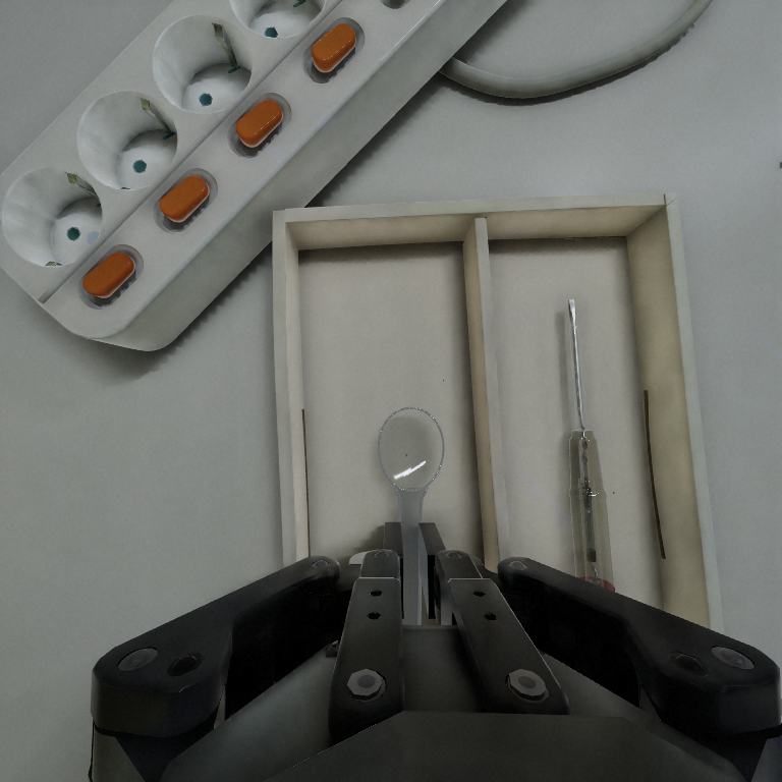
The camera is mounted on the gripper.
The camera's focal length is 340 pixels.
### Tell me the sideways offset of the power strip cord relative to the end effector.
right by 6.9 cm

### I'd like to know the vertical offset, gripper frame, from my fingers' line to the power strip cord.
up by 22.3 cm

### How far ahead, along the approach direction, is the power strip cord from the gripper fingers?
0.6 cm

